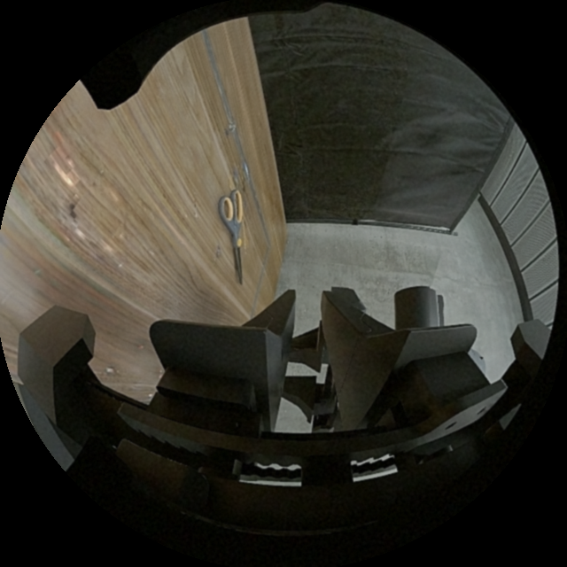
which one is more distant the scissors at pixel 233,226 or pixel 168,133 scissors at pixel 233,226
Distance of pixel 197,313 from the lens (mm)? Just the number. 296
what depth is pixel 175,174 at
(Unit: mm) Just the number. 201
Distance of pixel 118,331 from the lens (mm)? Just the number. 148
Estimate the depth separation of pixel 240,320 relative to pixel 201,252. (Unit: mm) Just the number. 192
